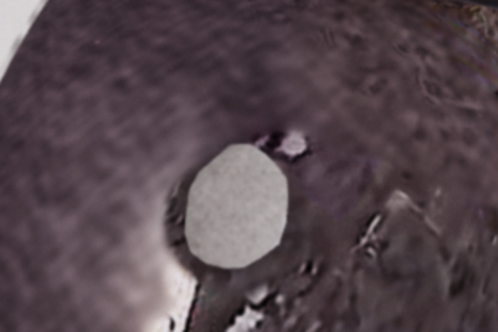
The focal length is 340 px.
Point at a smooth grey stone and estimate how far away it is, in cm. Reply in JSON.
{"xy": [221, 219], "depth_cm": 20.2}
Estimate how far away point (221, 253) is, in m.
0.20
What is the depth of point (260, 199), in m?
0.21
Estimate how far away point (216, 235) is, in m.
0.20
